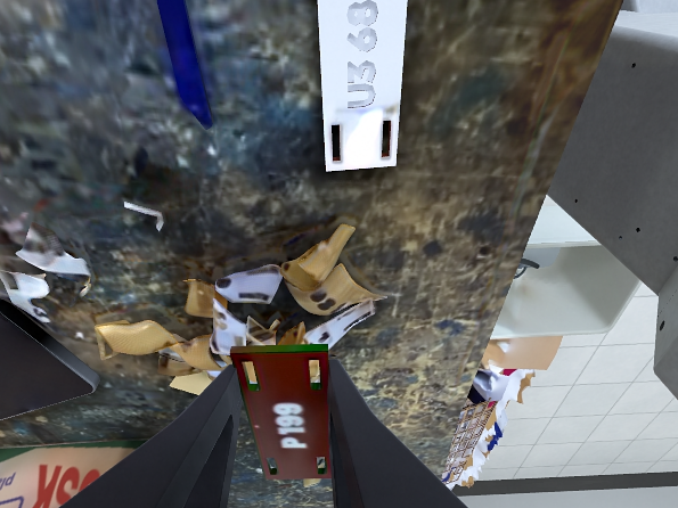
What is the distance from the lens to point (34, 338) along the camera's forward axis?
0.193 meters

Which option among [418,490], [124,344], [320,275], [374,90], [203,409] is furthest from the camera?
[124,344]

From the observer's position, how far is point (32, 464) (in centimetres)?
25.7

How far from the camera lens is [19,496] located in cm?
23.8

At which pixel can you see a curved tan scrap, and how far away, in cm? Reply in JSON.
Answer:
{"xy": [331, 291], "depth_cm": 18.5}

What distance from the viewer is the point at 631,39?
38.5 cm

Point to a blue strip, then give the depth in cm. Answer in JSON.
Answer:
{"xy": [177, 21], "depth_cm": 12.6}

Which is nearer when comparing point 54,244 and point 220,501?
point 220,501

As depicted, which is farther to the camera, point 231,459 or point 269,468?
point 269,468

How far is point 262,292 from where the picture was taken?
0.605ft

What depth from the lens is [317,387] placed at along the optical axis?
11.9 centimetres

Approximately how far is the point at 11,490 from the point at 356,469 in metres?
0.317

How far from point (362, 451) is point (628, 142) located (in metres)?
0.436

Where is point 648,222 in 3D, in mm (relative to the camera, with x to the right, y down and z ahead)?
(272, -26, 368)

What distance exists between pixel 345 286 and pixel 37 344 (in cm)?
17.1

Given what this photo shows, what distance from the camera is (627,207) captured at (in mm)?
391

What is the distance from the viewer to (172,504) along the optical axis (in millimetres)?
63

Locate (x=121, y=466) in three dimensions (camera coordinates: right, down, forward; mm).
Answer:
(-40, 39, 65)

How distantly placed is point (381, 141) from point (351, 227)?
0.130 feet
